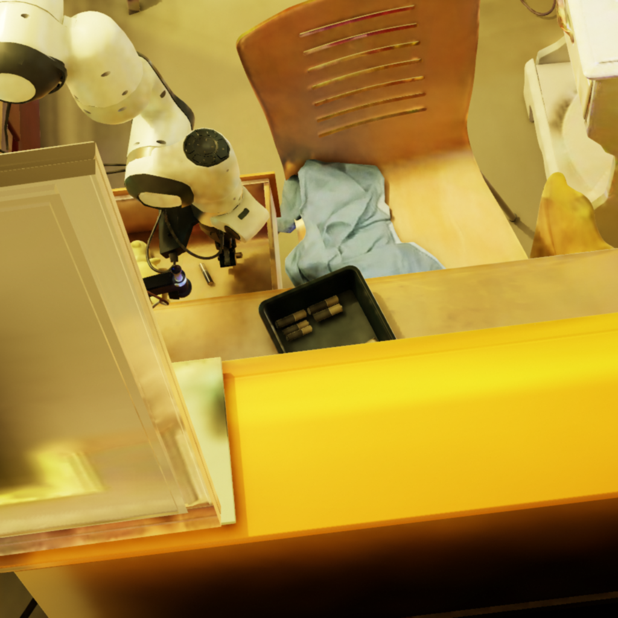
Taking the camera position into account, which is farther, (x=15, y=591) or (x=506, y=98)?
(x=506, y=98)

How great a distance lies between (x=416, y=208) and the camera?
294.0 cm

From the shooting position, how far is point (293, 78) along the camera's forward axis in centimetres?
278.8

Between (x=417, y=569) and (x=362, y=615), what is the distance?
7.75 inches

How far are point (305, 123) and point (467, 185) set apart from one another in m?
0.34

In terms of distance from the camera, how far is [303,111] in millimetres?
2852

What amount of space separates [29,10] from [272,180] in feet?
2.25

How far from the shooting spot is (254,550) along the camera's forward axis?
1.90 meters

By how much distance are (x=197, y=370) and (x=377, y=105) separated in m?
1.09

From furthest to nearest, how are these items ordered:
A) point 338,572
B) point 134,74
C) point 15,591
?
1. point 15,591
2. point 134,74
3. point 338,572

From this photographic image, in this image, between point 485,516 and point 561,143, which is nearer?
point 485,516

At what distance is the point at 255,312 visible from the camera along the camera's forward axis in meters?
2.47

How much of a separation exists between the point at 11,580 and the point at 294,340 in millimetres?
1016

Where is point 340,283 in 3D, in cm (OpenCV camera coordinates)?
(4.9, -4.1, 245.4)

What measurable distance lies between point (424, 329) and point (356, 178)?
595 millimetres

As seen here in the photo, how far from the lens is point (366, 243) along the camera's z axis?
2878 mm

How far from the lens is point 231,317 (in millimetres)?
2467

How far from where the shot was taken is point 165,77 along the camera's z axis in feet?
12.00

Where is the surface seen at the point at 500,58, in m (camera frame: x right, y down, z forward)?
(0.449, -0.587, 3.621)

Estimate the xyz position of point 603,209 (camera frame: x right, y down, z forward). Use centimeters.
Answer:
(60.9, -20.5, 318.8)

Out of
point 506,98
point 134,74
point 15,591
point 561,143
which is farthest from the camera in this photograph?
point 506,98

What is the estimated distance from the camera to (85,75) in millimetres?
2124

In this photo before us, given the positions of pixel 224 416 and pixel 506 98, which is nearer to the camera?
pixel 224 416
